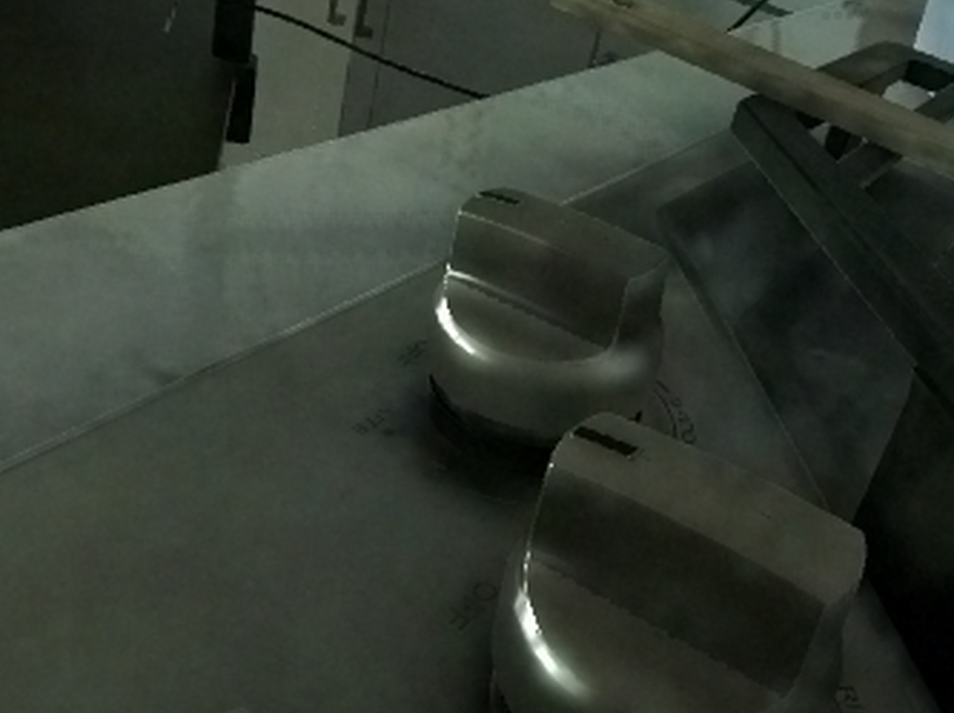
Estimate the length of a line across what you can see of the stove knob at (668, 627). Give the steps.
Actual span ~ 4.1 cm
Edge pixels: (507, 560), (836, 698)
Apparent span = sqrt((836 - 507)**2 + (698 - 560)**2) = 357 px
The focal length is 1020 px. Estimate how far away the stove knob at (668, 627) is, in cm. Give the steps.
Depth = focal length * actual span / apparent span = 1020 * 4.1 / 357 = 11.7 cm
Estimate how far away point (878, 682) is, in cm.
14.9
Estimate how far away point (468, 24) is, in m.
1.658
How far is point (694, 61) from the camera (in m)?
0.290
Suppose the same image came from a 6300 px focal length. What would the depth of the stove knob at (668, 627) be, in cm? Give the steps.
Depth = focal length * actual span / apparent span = 6300 * 4.1 / 357 = 72.4 cm
